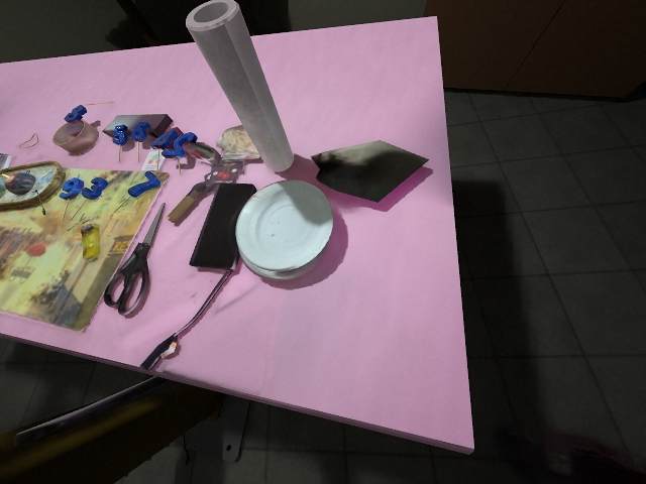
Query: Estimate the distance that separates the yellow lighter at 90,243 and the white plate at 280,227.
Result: 15.0 in.
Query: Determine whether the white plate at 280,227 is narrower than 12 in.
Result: Yes.
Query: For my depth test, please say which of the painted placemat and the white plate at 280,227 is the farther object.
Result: The painted placemat.
